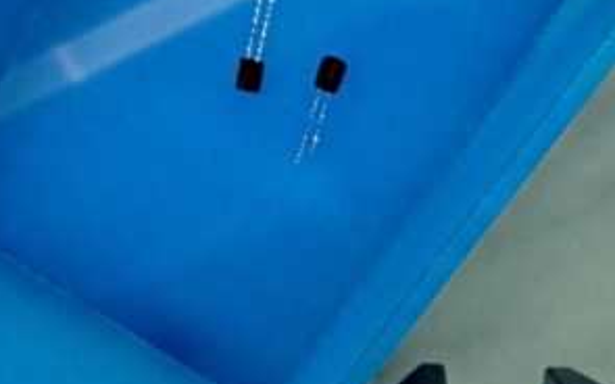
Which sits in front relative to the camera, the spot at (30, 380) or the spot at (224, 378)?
The spot at (30, 380).
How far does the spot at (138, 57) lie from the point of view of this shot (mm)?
About 178 millimeters.
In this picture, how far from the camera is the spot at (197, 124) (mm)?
About 179 millimeters.
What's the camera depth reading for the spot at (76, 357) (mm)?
About 176 millimeters.
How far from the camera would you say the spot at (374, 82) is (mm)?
About 168 millimeters.
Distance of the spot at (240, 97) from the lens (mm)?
About 176 millimeters.
